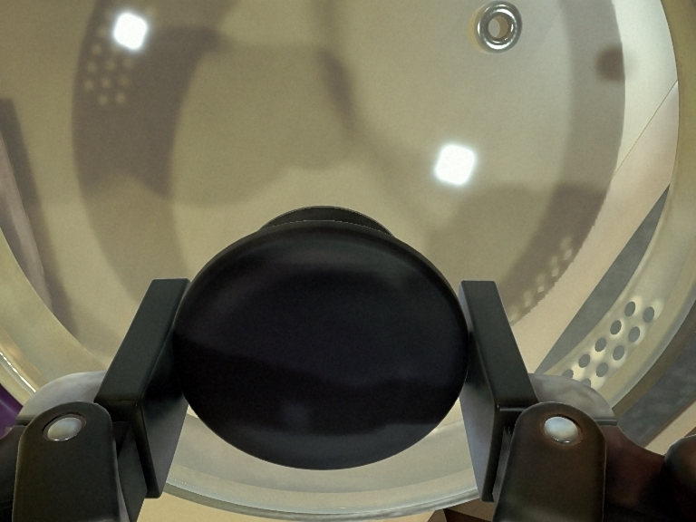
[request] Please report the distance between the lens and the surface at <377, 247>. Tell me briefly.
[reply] Roughly 10.3 centimetres.
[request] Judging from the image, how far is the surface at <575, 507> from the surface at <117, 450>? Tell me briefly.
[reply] Around 6.2 centimetres.
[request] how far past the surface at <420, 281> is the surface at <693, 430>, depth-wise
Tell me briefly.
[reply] 120.0 centimetres.
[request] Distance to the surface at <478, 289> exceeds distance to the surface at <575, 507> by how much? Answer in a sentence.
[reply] Depth difference is 4.6 centimetres.
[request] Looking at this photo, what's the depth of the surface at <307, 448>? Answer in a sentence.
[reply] Its depth is about 12.3 centimetres.
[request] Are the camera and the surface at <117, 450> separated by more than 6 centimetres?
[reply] yes
